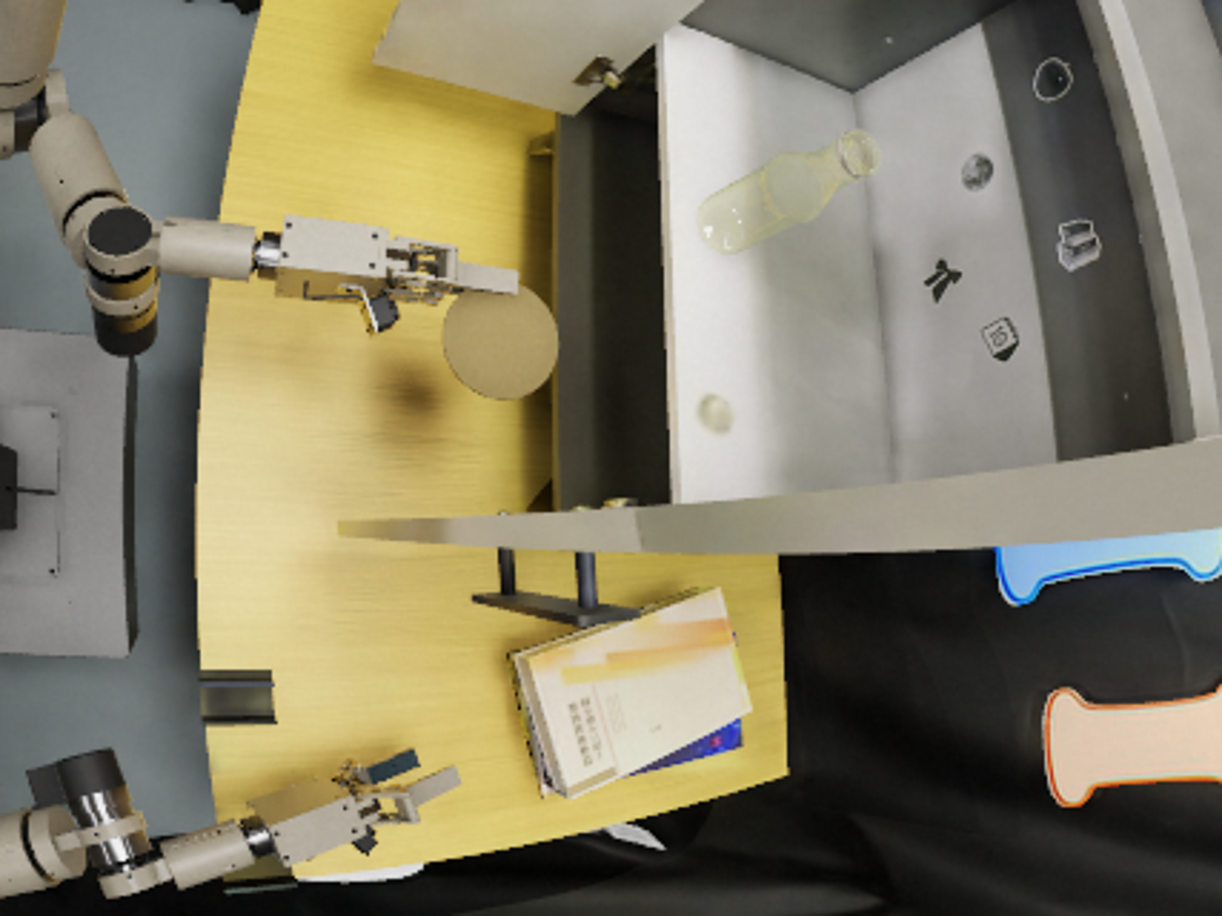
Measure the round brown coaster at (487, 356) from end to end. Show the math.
Real span ~ 8.7 cm
Edges: (500, 294), (500, 400)
Span in the image = 400 - 294 = 106 px
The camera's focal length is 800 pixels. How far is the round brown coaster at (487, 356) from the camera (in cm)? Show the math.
Distance from the camera = focal length * real span / span in the image = 800 * 8.7 / 106 = 65.7 cm
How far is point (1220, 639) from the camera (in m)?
0.706
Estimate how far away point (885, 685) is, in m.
1.012
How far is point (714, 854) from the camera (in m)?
1.160
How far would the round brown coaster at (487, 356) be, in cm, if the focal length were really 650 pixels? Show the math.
Distance from the camera = focal length * real span / span in the image = 650 * 8.7 / 106 = 53.3 cm
